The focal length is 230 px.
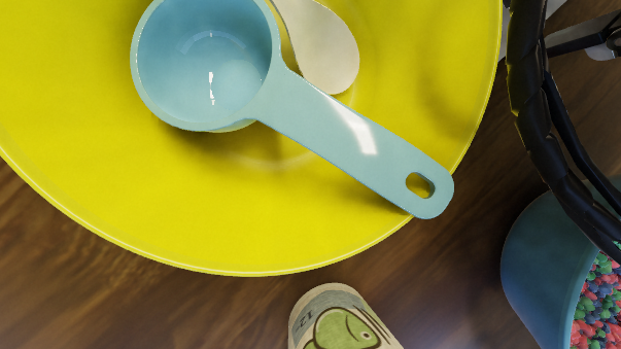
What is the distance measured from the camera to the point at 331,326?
0.124 m

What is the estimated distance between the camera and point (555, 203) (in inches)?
6.26

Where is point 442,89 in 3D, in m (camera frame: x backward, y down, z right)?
(-0.107, -0.039, 0.061)

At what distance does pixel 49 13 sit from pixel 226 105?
6.5 centimetres

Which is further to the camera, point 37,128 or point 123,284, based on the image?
point 123,284

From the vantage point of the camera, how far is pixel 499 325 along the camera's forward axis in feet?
0.676

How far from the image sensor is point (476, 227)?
7.28 inches

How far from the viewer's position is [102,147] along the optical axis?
90 mm

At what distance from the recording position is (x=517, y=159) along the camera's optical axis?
0.183 m

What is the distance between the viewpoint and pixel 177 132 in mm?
126

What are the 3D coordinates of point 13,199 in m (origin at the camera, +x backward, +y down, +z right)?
(-0.127, 0.013, -0.156)

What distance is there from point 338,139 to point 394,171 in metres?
0.025

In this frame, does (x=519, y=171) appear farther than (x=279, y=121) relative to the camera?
Yes

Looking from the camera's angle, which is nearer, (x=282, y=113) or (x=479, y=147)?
(x=282, y=113)

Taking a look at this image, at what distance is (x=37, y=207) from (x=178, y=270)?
0.079 metres

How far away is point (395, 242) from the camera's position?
6.83 inches

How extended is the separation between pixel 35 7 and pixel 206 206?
0.086 meters
